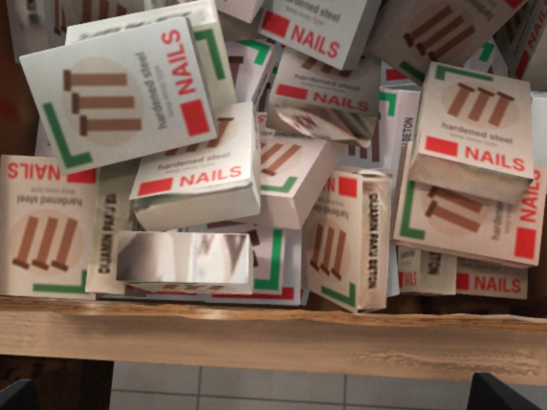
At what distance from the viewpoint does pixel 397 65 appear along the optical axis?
38.0 centimetres

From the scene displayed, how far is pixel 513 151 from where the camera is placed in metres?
0.329

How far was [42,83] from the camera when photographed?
30.3cm

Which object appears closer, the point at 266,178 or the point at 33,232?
the point at 266,178

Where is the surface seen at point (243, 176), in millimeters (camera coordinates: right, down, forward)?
(-16, -15, 296)

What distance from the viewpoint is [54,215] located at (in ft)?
1.201

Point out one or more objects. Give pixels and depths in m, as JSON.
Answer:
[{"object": "small white box", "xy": [122, 77], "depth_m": 0.305}]

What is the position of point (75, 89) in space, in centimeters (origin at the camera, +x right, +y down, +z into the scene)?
(-10.8, -6.3, 30.5)

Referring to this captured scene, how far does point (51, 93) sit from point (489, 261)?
28.7 cm

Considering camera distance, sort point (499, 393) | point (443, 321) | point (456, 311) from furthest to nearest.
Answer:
point (456, 311) → point (443, 321) → point (499, 393)

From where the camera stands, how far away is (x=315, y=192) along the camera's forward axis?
1.132 ft

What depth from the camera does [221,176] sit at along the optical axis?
0.986 ft

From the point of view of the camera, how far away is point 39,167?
0.366m

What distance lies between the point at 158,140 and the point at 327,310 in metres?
0.222

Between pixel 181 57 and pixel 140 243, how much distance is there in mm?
103

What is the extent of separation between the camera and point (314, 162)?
13.35 inches

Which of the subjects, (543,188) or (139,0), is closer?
(139,0)

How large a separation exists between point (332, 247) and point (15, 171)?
0.704 feet
